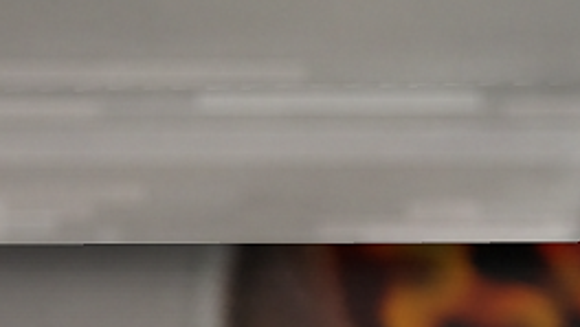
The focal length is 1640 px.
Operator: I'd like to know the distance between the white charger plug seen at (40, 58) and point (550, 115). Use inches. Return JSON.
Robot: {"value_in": 1.4}
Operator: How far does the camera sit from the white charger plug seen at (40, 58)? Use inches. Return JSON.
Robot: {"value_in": 4.5}
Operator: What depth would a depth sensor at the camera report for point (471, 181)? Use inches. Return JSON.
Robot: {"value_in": 4.8}
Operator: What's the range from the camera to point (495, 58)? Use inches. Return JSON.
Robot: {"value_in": 4.4}
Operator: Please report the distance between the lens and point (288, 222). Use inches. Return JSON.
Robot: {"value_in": 5.0}
